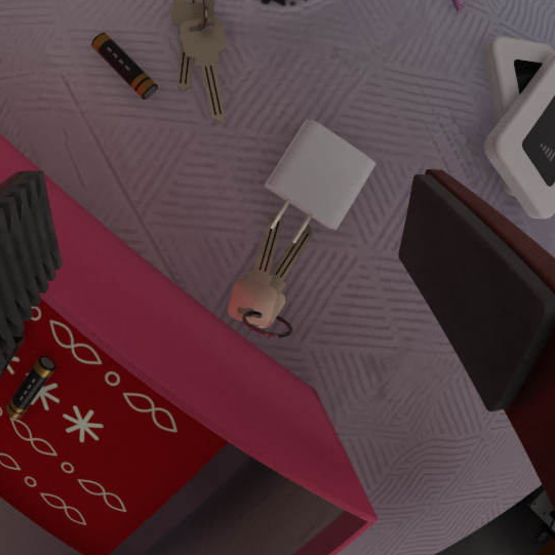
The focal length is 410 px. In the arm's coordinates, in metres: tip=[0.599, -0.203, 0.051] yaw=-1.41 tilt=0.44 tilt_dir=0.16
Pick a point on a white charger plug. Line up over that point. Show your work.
White charger plug: pixel (310, 174)
Where the gripper would land: (229, 213)
Offset right in the picture ≈ 0.036 m
Offset up in the picture ≈ 0.017 m
Picture right, in the arm's axes = (cos(yaw), sin(yaw)) = (cos(-1.41), sin(-1.41)) = (0.160, -0.987)
Picture up, in the arm's axes = (-sin(yaw), cos(yaw)) = (0.987, 0.160)
Move = offset right × picture right + offset up × picture up = 0.036 × (0.160, -0.987) + 0.017 × (0.987, 0.160) = (0.023, -0.033) m
Target = tip + move = (0.599, -0.203) + (0.023, -0.033) = (0.622, -0.236) m
Distance to move = √(0.023² + (-0.033)²) = 0.040 m
Already lined up (within 0.02 m)? 0.040 ≥ 0.02, so no
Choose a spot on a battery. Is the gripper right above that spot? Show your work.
Battery: pixel (24, 392)
Where the gripper would land: (229, 213)
Offset right in the picture ≈ -0.111 m
Offset up in the picture ≈ -0.093 m
Picture right, in the arm's axes = (cos(yaw), sin(yaw)) = (cos(-1.41), sin(-1.41)) = (0.160, -0.987)
Picture up, in the arm's axes = (-sin(yaw), cos(yaw)) = (0.987, 0.160)
Move = offset right × picture right + offset up × picture up = -0.111 × (0.160, -0.987) + (-0.093) × (0.987, 0.160) = (-0.110, 0.095) m
Target = tip + move = (0.599, -0.203) + (-0.110, 0.095) = (0.489, -0.108) m
Distance to move = √((-0.110)² + 0.095²) = 0.145 m
Lined up (within 0.02 m)? 0.145 ≥ 0.02, so no
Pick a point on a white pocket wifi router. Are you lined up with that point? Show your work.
White pocket wifi router: pixel (554, 106)
Where the gripper would land: (229, 213)
Offset right in the picture ≈ 0.182 m
Offset up in the picture ≈ 0.063 m
Picture right, in the arm's axes = (cos(yaw), sin(yaw)) = (cos(-1.41), sin(-1.41)) = (0.160, -0.987)
Picture up, in the arm's axes = (-sin(yaw), cos(yaw)) = (0.987, 0.160)
Move = offset right × picture right + offset up × picture up = 0.182 × (0.160, -0.987) + 0.063 × (0.987, 0.160) = (0.091, -0.170) m
Target = tip + move = (0.599, -0.203) + (0.091, -0.170) = (0.690, -0.373) m
Distance to move = √(0.091² + (-0.170)²) = 0.193 m
Lined up (within 0.02 m)? 0.193 ≥ 0.02, so no
